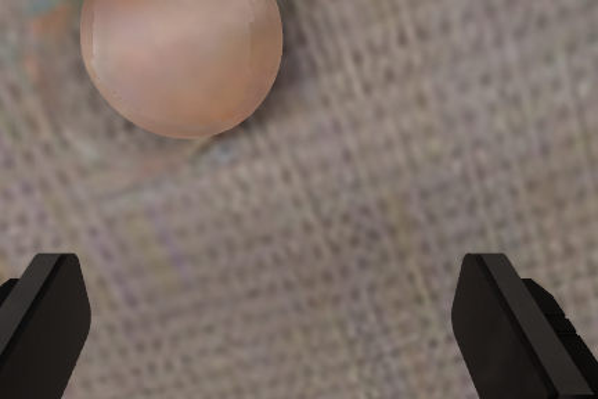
lateral gap from the fingertips to the point at (407, 38): right by 48 millimetres
forward gap from the gripper tips along the gripper's axis to the point at (187, 64): 47 millimetres
the point at (187, 64) side-to-side offset from the jaws: left by 23 millimetres
the point at (43, 72) offset left or right of the jaws: left by 83 millimetres
the point at (43, 72) approach depth from fingertips: 93 millimetres
